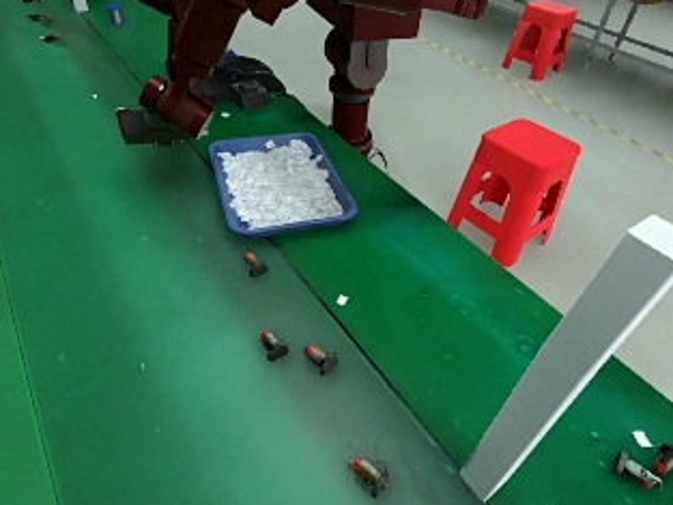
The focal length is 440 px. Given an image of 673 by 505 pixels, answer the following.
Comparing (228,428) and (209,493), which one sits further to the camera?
(228,428)

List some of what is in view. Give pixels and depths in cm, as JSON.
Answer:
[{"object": "blue tray", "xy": [312, 142], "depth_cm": 107.3}]

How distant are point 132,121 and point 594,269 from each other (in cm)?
194.6

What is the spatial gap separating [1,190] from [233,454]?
73.1cm

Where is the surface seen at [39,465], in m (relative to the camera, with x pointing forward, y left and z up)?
(0.524, 0.337, -0.245)

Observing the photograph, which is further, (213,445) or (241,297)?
(241,297)

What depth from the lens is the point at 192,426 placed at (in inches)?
22.63

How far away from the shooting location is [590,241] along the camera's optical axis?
2114 millimetres

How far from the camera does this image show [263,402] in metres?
0.60

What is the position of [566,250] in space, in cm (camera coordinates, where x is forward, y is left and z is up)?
(205.7, -110.4, 0.7)

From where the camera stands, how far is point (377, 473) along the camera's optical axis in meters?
0.52

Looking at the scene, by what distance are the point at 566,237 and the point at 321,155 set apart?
161.9 cm

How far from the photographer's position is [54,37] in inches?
58.64

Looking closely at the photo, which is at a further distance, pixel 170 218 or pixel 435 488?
pixel 170 218

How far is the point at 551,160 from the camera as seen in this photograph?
5.535 feet

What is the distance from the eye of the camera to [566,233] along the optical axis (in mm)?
2154

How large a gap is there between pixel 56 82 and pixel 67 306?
865 millimetres

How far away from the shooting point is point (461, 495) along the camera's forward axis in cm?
53.0
